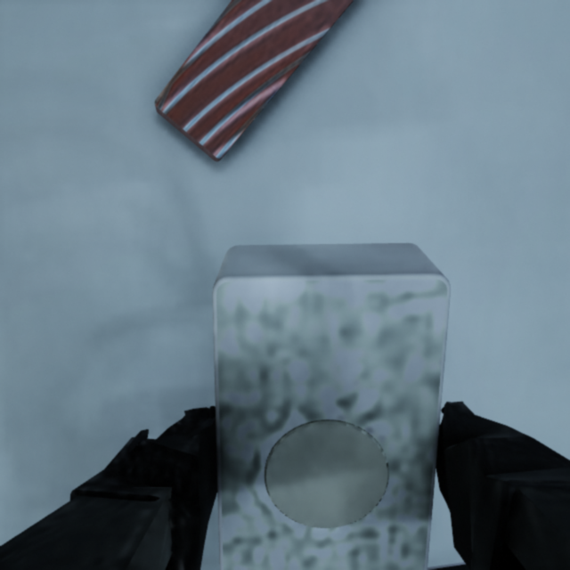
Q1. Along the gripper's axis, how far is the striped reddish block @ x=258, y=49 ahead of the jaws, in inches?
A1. The striped reddish block @ x=258, y=49 lies ahead of the gripper tips, along the gripper axis, by 3.7 in.

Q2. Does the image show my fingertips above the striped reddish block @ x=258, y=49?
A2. No.

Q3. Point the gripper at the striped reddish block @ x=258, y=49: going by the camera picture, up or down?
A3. In this camera frame, the fingers aim at the striped reddish block @ x=258, y=49 once they move up.

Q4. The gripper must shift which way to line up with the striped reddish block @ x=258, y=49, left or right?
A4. In the photo, the striped reddish block @ x=258, y=49 is found to the left of the gripper.

